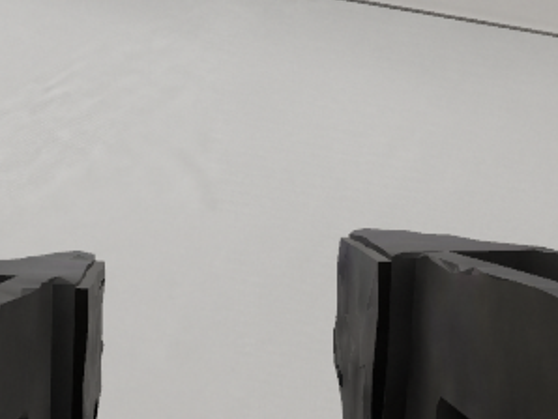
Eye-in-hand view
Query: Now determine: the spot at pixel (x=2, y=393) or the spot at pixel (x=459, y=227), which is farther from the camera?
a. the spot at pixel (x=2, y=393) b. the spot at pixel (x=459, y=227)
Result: b
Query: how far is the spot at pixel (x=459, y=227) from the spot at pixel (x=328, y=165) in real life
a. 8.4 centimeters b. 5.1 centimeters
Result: b
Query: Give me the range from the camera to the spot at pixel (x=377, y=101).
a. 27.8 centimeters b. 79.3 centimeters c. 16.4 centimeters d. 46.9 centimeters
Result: d
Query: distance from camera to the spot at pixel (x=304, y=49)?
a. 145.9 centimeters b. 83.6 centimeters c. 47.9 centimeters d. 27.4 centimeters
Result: c
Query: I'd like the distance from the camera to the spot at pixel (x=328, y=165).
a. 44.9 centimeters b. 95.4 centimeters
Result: a
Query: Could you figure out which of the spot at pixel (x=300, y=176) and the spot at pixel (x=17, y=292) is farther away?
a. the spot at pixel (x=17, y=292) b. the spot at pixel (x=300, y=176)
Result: b
